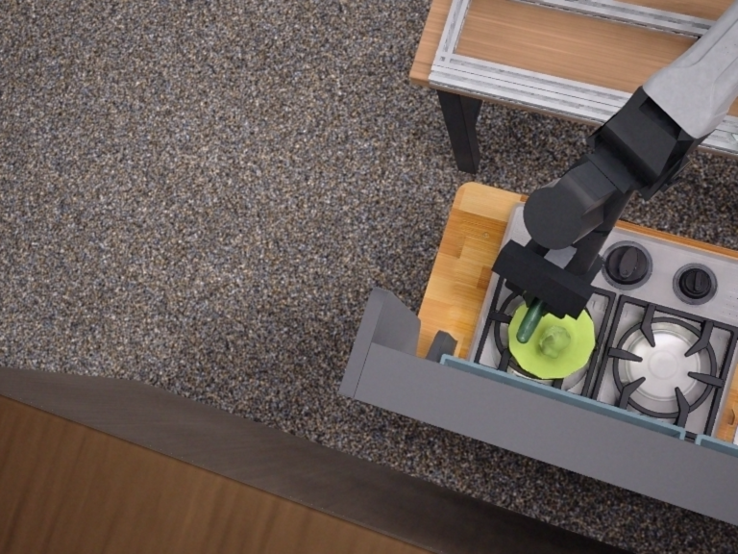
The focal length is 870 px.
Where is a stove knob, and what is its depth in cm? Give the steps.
Position in the image: (694, 286)
Edge pixels: (684, 272), (707, 295)
Apparent size = √((707 - 684)² + (295 - 272)²) = 33 px
Actual size ≈ 3.6 cm
Depth = focal length × actual size / apparent size = 870 × 3.6 / 33 = 94.9 cm
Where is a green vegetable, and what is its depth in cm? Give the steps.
Position in the image: (553, 334)
Edge pixels: (542, 353), (565, 329)
Apparent size = √((565 - 542)² + (353 - 329)²) = 33 px
Actual size ≈ 3.8 cm
Depth = focal length × actual size / apparent size = 870 × 3.8 / 33 = 100.2 cm
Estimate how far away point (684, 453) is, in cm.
50.5
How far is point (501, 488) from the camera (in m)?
1.537
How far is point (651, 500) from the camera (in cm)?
149.0
